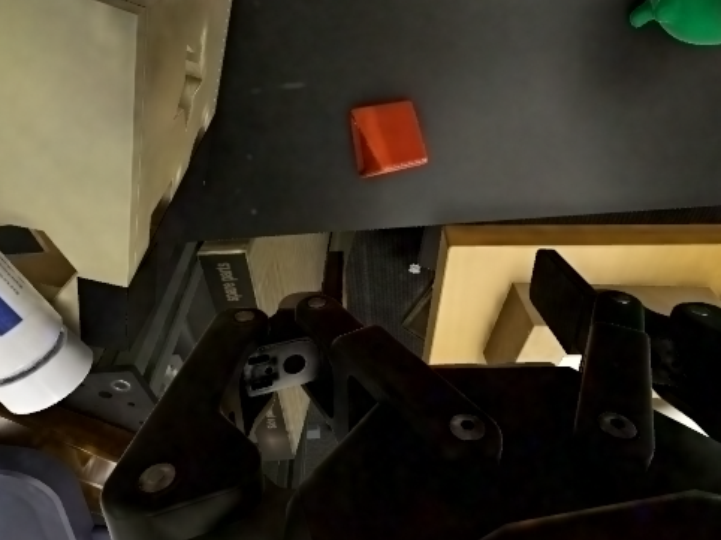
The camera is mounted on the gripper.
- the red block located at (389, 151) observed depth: 260 millimeters
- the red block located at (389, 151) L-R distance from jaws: 10 millimeters to the left
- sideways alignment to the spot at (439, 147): 25 millimeters to the right
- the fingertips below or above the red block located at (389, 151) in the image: below
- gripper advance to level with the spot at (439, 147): 140 millimeters
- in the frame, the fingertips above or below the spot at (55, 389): above
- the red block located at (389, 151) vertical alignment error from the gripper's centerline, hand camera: 24 millimeters up
